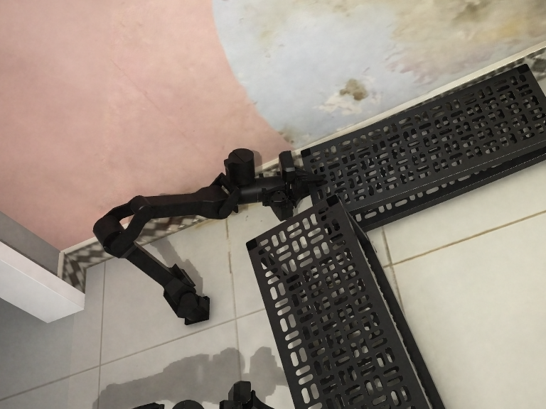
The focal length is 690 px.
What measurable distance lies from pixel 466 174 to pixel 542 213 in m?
0.173

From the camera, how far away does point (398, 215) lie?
5.124ft

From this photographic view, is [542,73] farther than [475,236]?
Yes

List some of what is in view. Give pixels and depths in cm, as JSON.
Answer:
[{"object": "black perforated rack", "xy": [519, 148], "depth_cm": 144.5}]

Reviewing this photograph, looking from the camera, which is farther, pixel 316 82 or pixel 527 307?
pixel 316 82

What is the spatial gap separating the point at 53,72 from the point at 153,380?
763 millimetres

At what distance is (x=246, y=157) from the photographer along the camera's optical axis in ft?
4.979

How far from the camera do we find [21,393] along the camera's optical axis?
6.106 feet

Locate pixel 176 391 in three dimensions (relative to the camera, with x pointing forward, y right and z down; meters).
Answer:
(1.632, -0.227, 0.442)

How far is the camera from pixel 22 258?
1760 millimetres

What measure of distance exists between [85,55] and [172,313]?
0.690 meters

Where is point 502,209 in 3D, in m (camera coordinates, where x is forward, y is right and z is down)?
(1.484, 0.493, 0.010)

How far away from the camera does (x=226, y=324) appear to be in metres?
1.666

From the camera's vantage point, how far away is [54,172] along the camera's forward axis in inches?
66.10

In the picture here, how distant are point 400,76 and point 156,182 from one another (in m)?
0.655

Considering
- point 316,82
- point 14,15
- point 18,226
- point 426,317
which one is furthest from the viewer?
point 18,226

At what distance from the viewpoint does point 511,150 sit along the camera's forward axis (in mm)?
1449

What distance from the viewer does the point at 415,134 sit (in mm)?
1695
